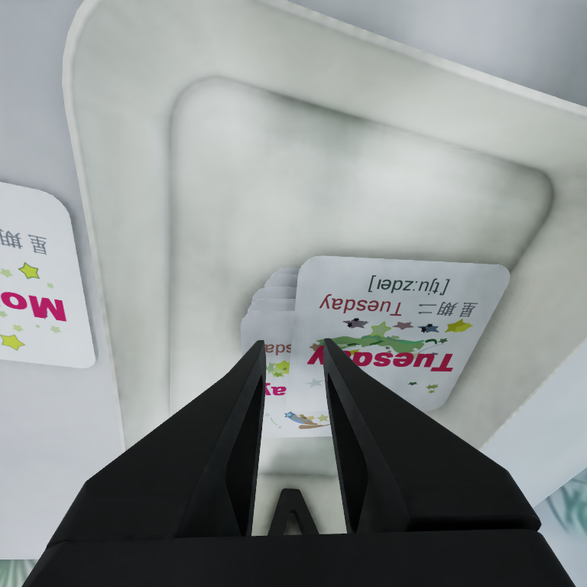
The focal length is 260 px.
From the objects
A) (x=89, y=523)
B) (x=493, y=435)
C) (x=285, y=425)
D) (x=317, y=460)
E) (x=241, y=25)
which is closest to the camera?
(x=89, y=523)

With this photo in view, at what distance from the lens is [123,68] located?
0.07 meters

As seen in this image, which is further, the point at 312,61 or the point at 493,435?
the point at 493,435

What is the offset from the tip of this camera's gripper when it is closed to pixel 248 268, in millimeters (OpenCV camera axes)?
(-22, -37, 7)

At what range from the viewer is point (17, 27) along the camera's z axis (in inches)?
3.27

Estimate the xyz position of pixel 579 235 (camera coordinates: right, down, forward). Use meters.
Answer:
(0.120, -0.024, 0.110)

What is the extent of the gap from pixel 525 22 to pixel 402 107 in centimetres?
5.6

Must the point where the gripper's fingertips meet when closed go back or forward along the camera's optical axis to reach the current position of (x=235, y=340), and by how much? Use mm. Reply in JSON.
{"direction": "forward", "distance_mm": 27}

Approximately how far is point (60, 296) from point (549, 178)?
23.0 cm

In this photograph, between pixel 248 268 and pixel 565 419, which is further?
pixel 565 419

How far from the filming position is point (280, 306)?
0.412 feet

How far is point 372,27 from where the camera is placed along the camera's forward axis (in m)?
0.09

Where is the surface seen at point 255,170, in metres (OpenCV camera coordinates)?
(-0.015, -0.049, 0.104)

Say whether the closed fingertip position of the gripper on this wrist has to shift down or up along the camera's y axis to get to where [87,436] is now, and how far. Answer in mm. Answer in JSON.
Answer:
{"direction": "down", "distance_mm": 76}

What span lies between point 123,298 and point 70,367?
4.02 inches

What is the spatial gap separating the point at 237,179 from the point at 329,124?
0.04 m

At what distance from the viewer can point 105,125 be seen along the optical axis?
6.9 centimetres

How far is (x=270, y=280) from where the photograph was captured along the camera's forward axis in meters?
0.12

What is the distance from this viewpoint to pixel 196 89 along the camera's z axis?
3.58 inches

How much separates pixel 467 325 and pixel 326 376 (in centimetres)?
8.0

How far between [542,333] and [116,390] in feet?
0.60

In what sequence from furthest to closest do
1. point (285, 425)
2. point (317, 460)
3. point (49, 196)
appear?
point (317, 460)
point (285, 425)
point (49, 196)

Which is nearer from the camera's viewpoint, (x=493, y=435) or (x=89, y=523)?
(x=89, y=523)

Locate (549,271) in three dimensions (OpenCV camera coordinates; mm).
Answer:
(116, -10, 119)

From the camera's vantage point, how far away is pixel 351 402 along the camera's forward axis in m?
0.07

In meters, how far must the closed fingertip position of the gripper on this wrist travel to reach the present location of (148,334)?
0.07

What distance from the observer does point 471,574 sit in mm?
32
